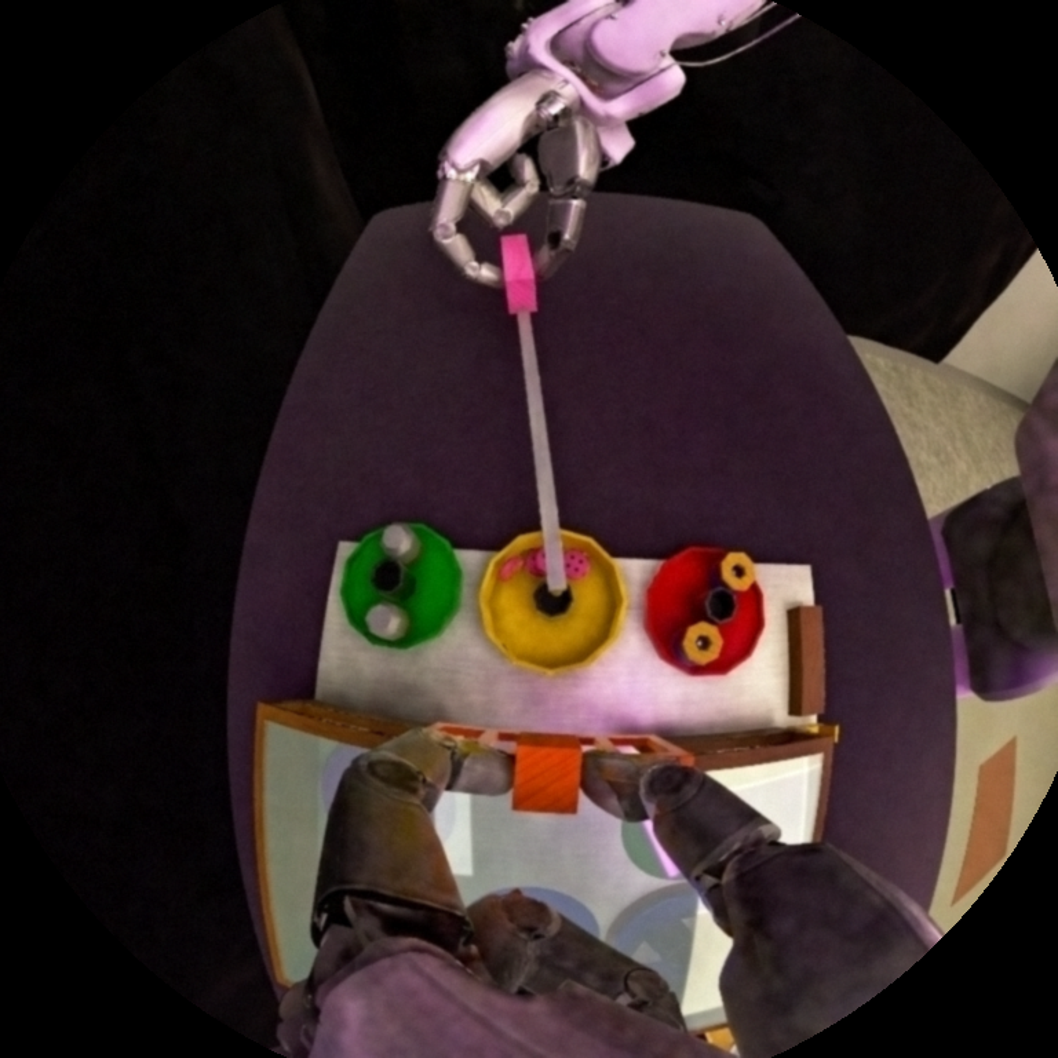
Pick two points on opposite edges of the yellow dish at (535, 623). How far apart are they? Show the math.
True span ≈ 7.4 cm
Opposite edges: (501, 549), (603, 651)
Span in pixels = √((603 - 501)² + (651 - 549)²) = 144 px
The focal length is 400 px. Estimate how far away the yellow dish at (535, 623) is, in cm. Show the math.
Distance from the camera = focal length · true span / span in pixels = 400 · 7.4 / 144 = 20.6 cm
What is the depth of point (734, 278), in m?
0.34
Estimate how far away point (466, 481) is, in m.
0.26
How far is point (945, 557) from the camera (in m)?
0.31
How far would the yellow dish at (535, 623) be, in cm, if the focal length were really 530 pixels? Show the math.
Distance from the camera = focal length · true span / span in pixels = 530 · 7.4 / 144 = 27.2 cm
